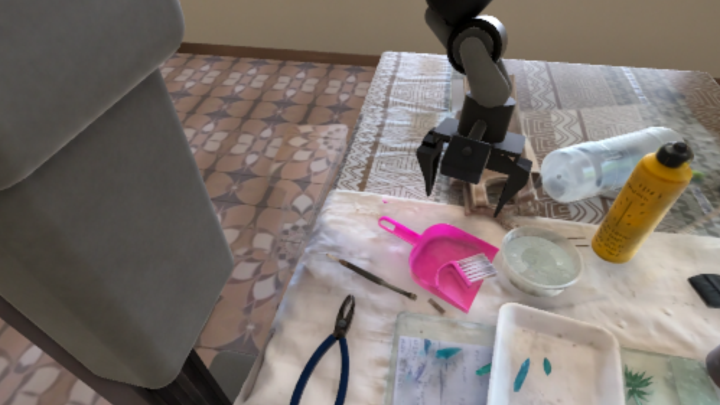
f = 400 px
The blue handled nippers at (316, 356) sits 0.525 m from the camera.
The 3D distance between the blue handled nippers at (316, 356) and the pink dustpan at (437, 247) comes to 0.263 m.
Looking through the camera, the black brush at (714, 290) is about 0.587 m away.
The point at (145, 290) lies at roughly 0.334 m from the camera.
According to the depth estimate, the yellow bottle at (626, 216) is 0.574 m from the camera.
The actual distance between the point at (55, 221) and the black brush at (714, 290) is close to 0.790 m.
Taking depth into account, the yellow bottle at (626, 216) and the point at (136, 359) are 0.627 m apart.
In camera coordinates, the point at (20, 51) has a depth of 0.181 m.
